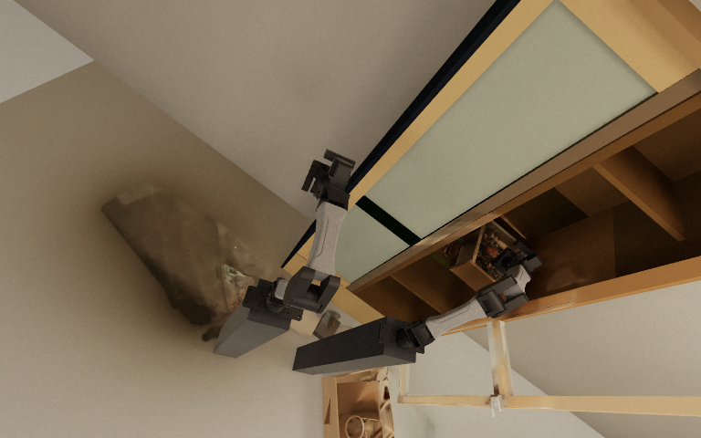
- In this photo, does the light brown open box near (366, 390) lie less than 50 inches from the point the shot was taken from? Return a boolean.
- False
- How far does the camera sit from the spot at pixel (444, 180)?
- Judging by eye, the spot at pixel (444, 180) is 47.0 inches from the camera.
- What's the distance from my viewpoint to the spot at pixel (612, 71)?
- The camera sees the spot at pixel (612, 71) at a depth of 30.1 inches.
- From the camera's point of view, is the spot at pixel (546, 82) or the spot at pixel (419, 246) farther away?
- For the spot at pixel (419, 246) versus the spot at pixel (546, 82), the deeper object is the spot at pixel (419, 246).
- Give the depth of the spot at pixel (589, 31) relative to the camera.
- The spot at pixel (589, 31) appears at a camera distance of 28.9 inches.
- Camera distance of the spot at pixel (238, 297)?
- The camera is separated from the spot at pixel (238, 297) by 82.5 inches.
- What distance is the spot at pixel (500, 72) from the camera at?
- The scene depth at the spot at pixel (500, 72) is 34.2 inches.
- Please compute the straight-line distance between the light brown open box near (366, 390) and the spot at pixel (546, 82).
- Going straight from the light brown open box near (366, 390) to the spot at pixel (546, 82) covers 77.8 inches.
